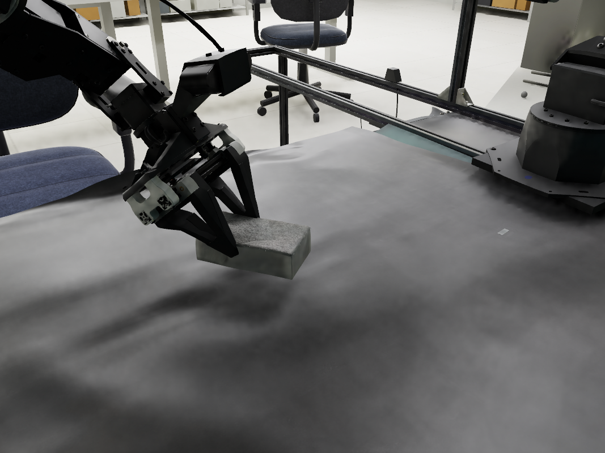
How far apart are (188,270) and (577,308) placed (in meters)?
0.393

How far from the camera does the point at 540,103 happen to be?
732mm

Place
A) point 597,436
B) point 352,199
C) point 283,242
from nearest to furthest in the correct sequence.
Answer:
point 597,436 < point 283,242 < point 352,199

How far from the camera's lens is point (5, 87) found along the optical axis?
4.482 ft

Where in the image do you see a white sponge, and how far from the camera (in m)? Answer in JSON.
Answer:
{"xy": [256, 244], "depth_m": 0.502}

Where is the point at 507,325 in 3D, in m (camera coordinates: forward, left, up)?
(0.484, -0.190, -0.092)

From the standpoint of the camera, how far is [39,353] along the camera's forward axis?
1.483ft

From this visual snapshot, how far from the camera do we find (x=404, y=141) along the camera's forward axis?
88.9 cm

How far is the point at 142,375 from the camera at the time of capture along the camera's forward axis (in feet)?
1.416

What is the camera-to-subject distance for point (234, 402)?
40.7cm

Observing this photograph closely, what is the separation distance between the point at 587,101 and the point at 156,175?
54.4 cm

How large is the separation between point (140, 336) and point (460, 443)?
0.935 feet

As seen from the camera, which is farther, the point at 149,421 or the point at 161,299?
the point at 161,299

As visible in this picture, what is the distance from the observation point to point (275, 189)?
2.397 ft

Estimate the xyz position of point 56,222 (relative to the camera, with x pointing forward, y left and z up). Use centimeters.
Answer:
(65.3, 31.0, 0.5)

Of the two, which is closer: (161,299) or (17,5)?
(17,5)

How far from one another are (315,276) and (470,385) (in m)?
0.194

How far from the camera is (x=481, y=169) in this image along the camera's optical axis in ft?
2.533
